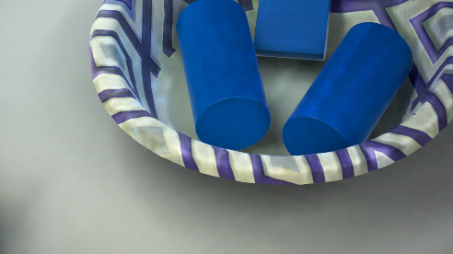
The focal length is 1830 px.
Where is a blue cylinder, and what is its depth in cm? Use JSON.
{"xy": [327, 113], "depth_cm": 68.9}
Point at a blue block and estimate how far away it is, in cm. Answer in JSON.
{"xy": [302, 34], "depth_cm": 74.3}
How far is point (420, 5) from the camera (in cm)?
73.4
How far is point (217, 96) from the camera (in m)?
0.70
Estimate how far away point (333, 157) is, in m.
0.66
